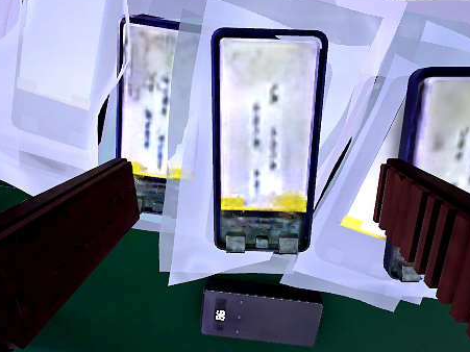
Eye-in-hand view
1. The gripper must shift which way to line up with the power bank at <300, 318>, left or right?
right
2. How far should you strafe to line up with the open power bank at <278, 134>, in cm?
right by 1.2 cm
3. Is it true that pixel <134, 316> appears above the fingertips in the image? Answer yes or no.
no
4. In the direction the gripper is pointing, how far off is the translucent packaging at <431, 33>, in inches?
approx. 3.7 in
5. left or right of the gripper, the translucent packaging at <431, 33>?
right
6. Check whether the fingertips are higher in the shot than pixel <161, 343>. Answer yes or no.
yes
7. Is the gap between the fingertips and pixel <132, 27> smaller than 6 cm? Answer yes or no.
no
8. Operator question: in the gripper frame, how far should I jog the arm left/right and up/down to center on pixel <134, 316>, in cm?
left by 15.7 cm and down by 25.0 cm
